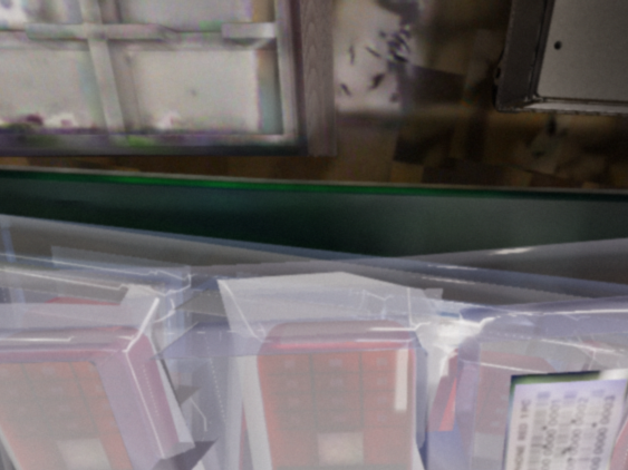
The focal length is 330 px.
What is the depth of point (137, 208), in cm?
15.3
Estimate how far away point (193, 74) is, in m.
0.294
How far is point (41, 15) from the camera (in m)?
0.278
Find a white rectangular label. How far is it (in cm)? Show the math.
Pixel: (563, 453)
Edges: (504, 441), (613, 451)
Apparent span = √((613 − 504)² + (451 − 441)²) = 109 px
True span ≈ 4.1 cm
Depth = focal length × true span / apparent span = 330 × 4.1 / 109 = 12.4 cm
